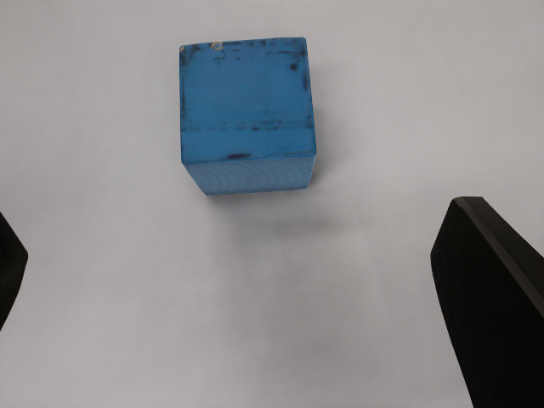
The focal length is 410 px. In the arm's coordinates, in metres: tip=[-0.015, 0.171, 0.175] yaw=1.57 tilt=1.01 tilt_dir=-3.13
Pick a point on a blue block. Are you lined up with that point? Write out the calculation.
Blue block: at (264, 124)
Where the gripper would land if lowered vertically: (252, 262)
Error right in the image ≈ 0.007 m
Error up in the image ≈ 0.047 m
Image right, in the arm's axes = (cos(yaw), sin(yaw)) = (cos(1.57), sin(1.57)) = (0.001, 1.000)
Image up, in the arm's axes = (-sin(yaw), cos(yaw)) = (-1.000, 0.001)
Move = error right × image right + error up × image up = 0.007 × (0.001, 1.000) + 0.047 × (-1.000, 0.001) = (-0.047, 0.007) m
Goal = tip + move = (-0.015, 0.171) + (-0.047, 0.007) = (-0.062, 0.178) m
Length of the move = √((-0.047)² + 0.007²) = 0.048 m
Lined up (within 0.02 m)? 0.048 ≥ 0.02, so no
